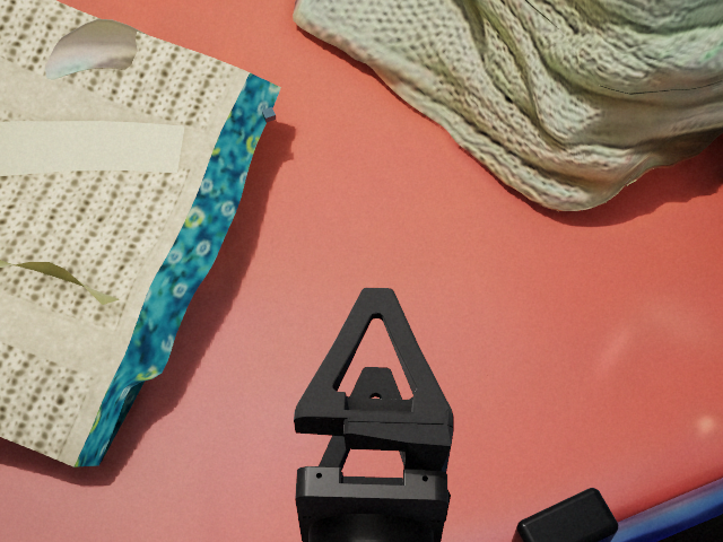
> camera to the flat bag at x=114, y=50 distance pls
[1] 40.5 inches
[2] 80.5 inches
[1]
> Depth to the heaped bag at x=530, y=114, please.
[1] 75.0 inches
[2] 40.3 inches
[2]
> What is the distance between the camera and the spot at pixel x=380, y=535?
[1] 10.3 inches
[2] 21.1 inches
[2]
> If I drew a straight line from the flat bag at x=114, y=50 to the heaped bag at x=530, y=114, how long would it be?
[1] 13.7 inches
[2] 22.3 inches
[1]
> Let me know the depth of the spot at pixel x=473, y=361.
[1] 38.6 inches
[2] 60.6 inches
[1]
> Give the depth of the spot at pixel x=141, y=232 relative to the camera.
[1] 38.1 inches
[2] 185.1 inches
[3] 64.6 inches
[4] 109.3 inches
[1]
